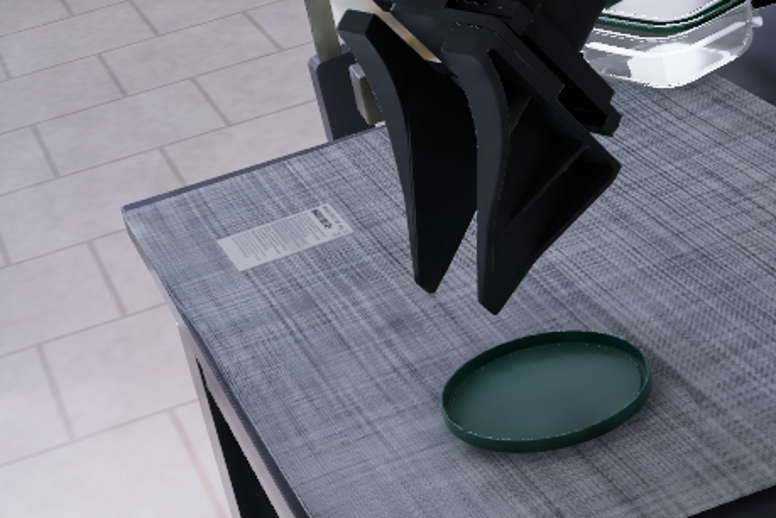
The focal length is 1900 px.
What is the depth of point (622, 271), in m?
0.865
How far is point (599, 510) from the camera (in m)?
0.698
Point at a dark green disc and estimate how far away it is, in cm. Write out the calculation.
Location: (526, 385)
Endpoints: (441, 412), (650, 370)
Span in the image = √((650 − 441)² + (412 − 370)²) = 213 px
Physical span ≈ 8.8 cm
Distance from the camera = focal length × physical span ÷ span in the image = 1900 × 8.8 ÷ 213 = 78.5 cm
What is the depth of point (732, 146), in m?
0.966
